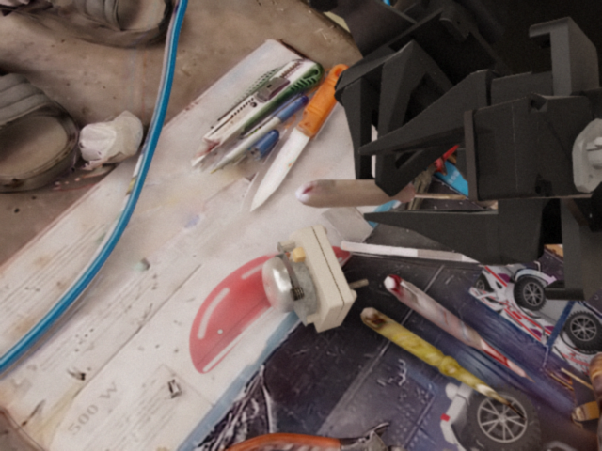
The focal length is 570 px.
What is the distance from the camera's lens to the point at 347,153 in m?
0.53

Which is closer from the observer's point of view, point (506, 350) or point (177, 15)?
point (506, 350)

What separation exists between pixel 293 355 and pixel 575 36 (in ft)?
0.97

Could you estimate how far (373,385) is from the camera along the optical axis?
425 millimetres

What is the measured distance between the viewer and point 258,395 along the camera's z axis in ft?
1.34

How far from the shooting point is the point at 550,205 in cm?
24.7

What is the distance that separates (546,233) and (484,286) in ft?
0.79

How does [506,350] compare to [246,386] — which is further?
[506,350]

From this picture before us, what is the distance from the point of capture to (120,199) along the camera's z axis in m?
0.47

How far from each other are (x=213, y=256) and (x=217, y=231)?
23 mm

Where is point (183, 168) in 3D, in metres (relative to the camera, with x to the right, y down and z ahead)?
(-0.102, -0.050, 0.492)

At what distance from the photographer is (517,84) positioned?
0.21m

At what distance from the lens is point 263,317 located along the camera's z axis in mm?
439

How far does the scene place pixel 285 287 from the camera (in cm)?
40.0

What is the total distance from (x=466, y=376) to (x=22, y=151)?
0.39 meters

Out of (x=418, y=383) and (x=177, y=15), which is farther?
(x=177, y=15)

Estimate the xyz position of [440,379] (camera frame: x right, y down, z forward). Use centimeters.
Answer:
(10.8, 11.8, 43.5)
